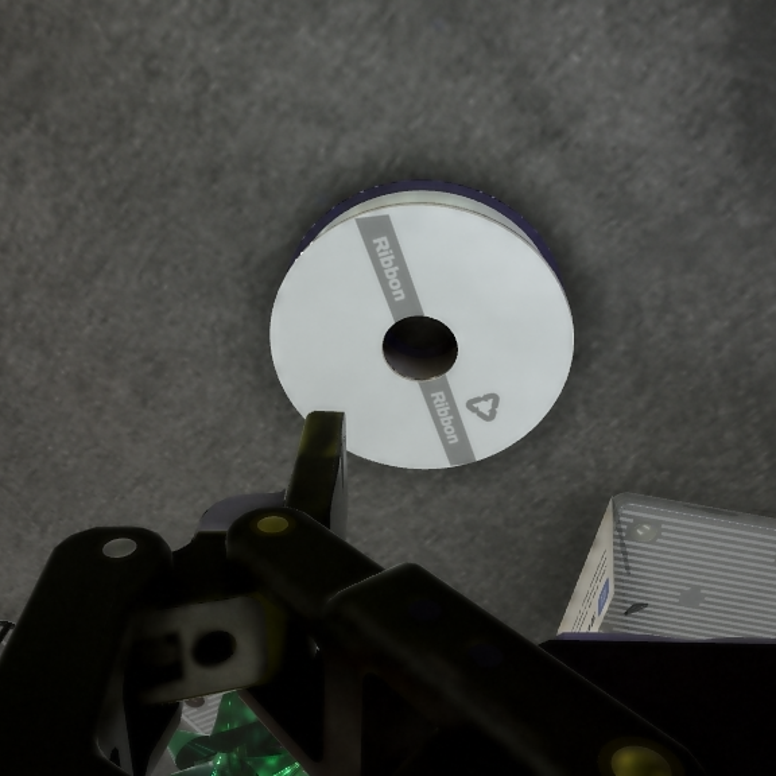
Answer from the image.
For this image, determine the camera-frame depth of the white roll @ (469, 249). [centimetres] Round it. I'd estimate 22 centimetres.
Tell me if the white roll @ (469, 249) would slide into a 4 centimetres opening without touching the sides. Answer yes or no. No
